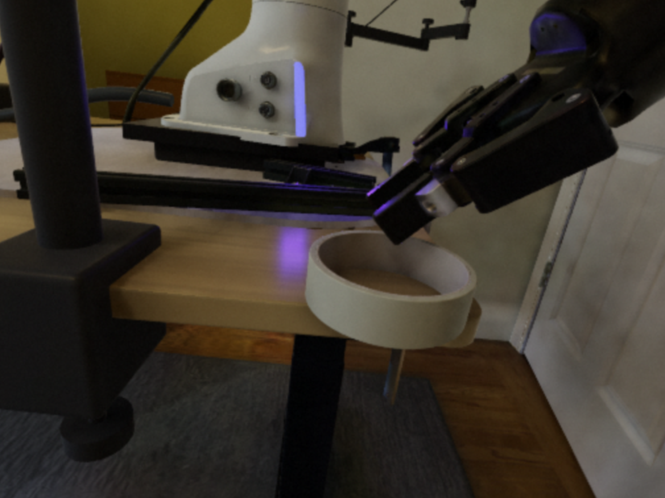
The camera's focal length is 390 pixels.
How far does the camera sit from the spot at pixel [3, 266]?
about 6.7 inches
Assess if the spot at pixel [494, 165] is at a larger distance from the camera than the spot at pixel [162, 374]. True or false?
false
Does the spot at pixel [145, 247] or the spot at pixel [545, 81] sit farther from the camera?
the spot at pixel [145, 247]
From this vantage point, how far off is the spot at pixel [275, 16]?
about 16.1 inches
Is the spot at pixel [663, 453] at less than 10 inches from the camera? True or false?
false
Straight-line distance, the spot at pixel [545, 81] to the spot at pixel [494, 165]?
about 2.3 inches
